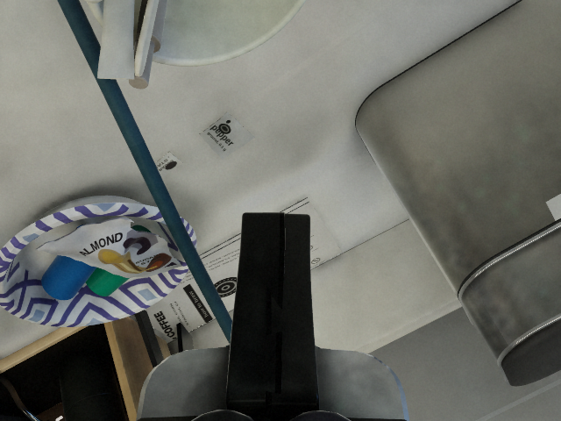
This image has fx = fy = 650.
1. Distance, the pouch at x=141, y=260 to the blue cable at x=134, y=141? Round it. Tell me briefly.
Around 19 cm, point to point.
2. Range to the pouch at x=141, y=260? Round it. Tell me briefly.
Estimated at 48 cm.
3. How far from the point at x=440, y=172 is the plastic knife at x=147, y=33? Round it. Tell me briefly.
approx 27 cm
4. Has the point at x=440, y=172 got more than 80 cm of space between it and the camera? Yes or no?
No
